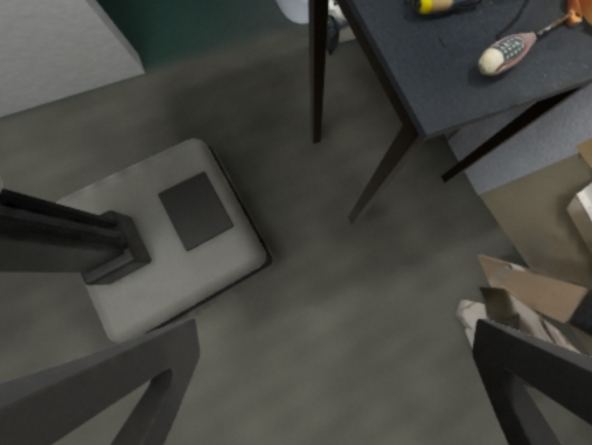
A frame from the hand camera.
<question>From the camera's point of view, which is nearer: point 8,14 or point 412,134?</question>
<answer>Point 412,134 is nearer the lens.</answer>
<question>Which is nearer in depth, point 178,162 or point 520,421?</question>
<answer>Point 520,421 is closer to the camera.</answer>
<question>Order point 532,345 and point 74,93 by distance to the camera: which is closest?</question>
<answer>The nearer one is point 532,345.</answer>
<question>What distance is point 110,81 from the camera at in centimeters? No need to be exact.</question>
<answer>The camera is 120 cm from point 110,81.</answer>
